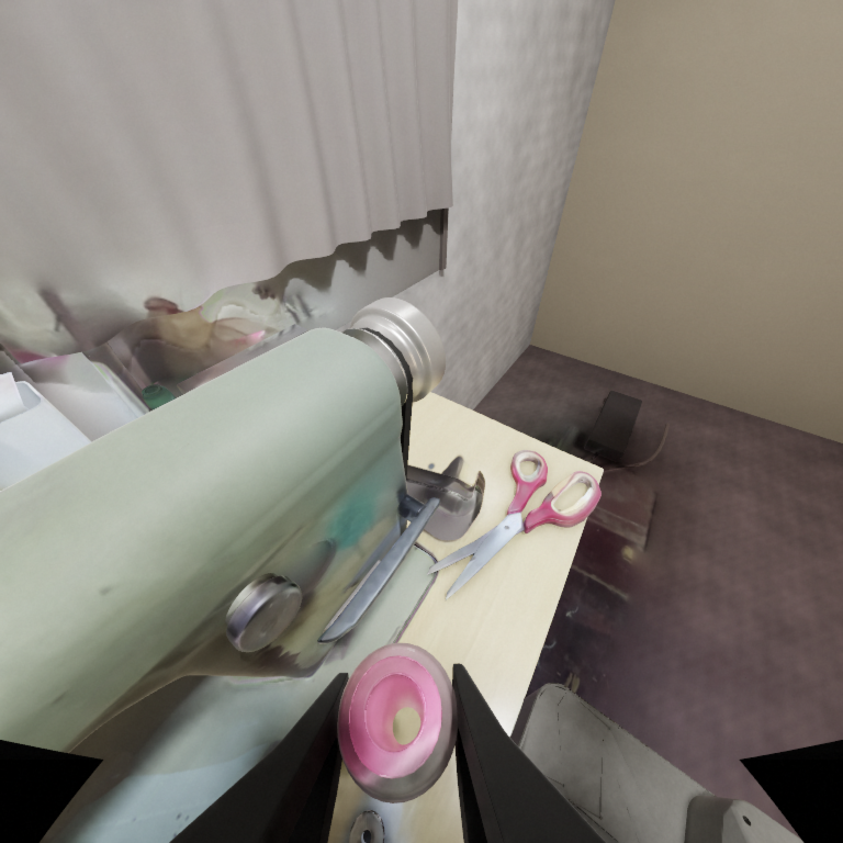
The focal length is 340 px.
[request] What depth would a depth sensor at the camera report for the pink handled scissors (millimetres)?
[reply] 337 mm
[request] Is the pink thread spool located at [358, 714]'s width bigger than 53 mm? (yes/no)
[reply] no
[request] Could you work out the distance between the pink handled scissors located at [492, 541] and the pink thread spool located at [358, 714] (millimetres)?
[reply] 275 mm
